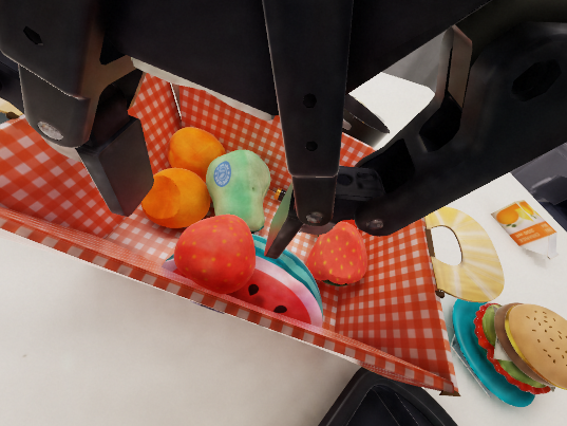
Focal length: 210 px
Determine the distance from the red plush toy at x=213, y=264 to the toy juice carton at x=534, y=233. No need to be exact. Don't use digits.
Fifty-one centimetres
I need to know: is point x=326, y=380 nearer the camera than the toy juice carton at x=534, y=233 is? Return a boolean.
True
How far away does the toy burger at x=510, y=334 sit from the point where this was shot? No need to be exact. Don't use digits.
Twenty centimetres
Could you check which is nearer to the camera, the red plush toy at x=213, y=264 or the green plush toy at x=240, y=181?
The red plush toy
